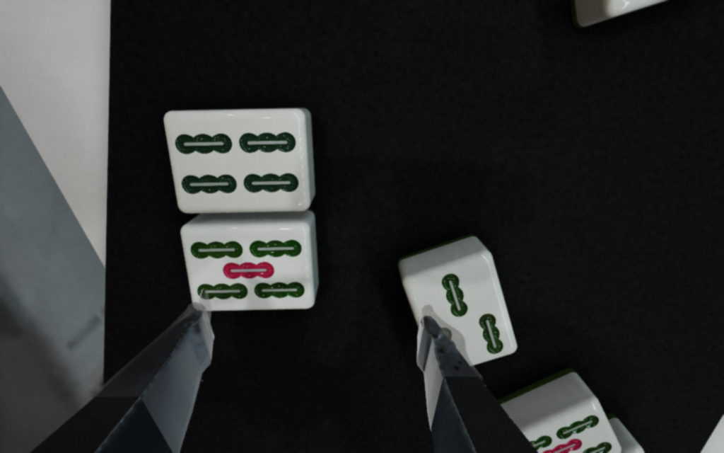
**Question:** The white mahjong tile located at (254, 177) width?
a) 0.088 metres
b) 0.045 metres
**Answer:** b

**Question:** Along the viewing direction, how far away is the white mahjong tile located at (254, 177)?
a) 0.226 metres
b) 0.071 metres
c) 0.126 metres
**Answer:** c

